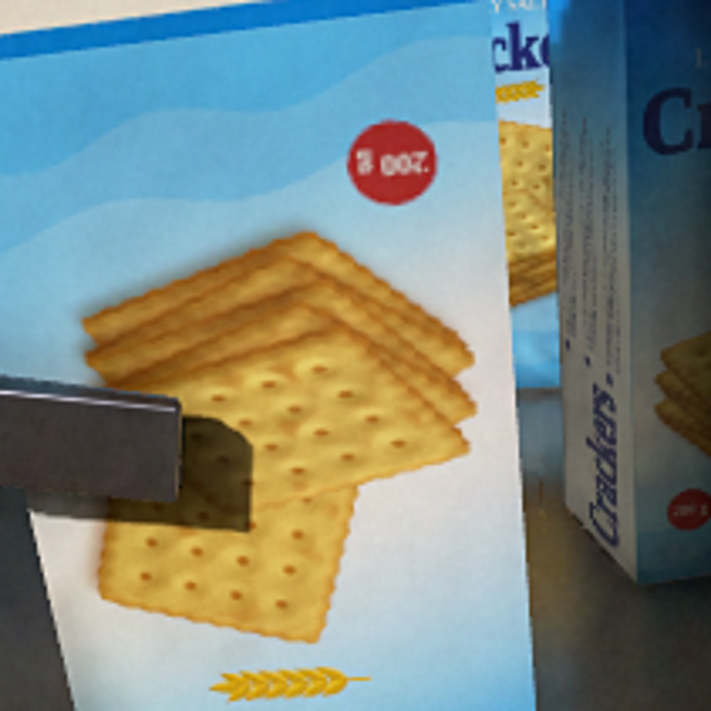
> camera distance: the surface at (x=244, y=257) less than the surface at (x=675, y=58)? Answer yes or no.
yes
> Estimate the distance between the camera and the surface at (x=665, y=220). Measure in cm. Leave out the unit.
38.0
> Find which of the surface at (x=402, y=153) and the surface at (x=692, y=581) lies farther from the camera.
surface at (x=692, y=581)
